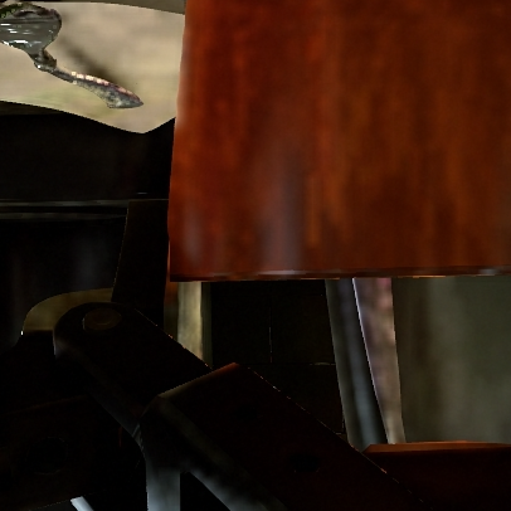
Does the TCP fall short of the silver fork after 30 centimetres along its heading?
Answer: no
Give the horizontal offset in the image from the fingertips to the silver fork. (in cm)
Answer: left 8.8 centimetres
